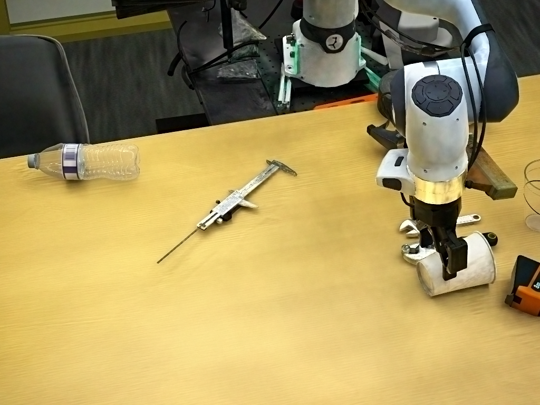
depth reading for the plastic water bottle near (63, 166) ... 1.81 meters
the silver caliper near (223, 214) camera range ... 1.76 meters
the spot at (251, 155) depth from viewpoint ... 1.91 meters
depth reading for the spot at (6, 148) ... 1.94 meters
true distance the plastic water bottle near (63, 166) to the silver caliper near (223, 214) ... 0.31 meters
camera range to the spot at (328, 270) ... 1.68 meters
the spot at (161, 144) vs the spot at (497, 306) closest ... the spot at (497, 306)
